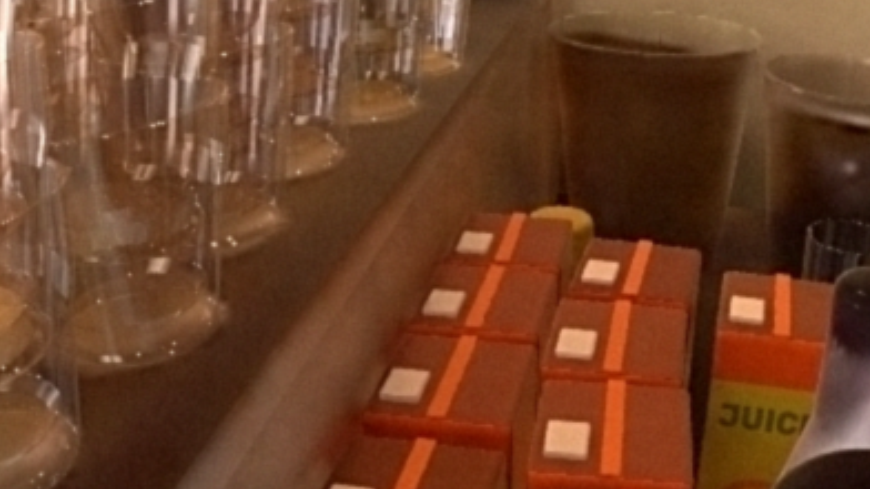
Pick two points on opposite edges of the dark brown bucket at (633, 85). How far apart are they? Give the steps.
Real span ~ 17.7 cm
Edge pixels: (561, 115), (738, 153)
Apparent span = sqrt((738 - 561)**2 + (153 - 115)**2) = 181 px
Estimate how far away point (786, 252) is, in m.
0.934
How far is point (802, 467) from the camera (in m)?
0.271
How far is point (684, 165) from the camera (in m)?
0.948
